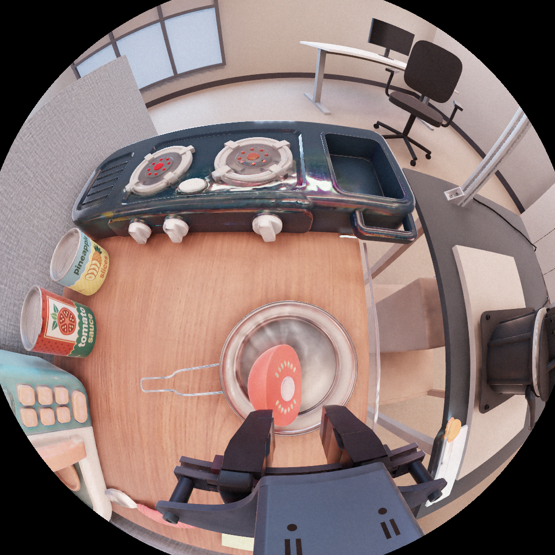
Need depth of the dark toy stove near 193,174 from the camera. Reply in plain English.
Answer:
It's 18.2 cm away.
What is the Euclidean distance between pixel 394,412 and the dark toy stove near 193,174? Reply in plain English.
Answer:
Best guess: 111.8 cm.
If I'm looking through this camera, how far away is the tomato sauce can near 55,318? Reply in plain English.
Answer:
I'd estimate 10.6 cm.
